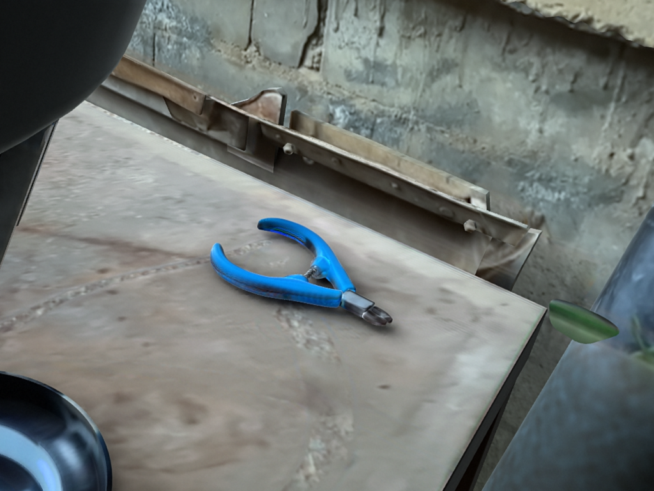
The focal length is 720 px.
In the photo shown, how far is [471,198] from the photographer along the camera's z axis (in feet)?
2.790

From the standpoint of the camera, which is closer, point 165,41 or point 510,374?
point 510,374

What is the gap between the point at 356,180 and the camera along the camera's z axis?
910mm

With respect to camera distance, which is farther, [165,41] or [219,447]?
[165,41]

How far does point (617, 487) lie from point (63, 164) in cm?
59.5

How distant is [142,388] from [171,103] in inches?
29.14

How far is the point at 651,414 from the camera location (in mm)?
692

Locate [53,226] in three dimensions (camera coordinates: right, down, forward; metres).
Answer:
(-0.143, -0.010, 0.378)

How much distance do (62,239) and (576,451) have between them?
1.859 ft

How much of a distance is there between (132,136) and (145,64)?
1.642 feet

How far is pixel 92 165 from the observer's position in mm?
442

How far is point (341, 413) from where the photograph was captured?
308 mm

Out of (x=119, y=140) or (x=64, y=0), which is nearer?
(x=64, y=0)

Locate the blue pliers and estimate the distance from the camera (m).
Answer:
[319, 294], 0.358 m

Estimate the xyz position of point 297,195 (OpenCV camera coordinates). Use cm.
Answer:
(-3.9, -6.6, 95.7)

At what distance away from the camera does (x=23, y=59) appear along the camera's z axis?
0.062m

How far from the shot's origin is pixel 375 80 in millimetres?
968

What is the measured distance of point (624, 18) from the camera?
2.342ft
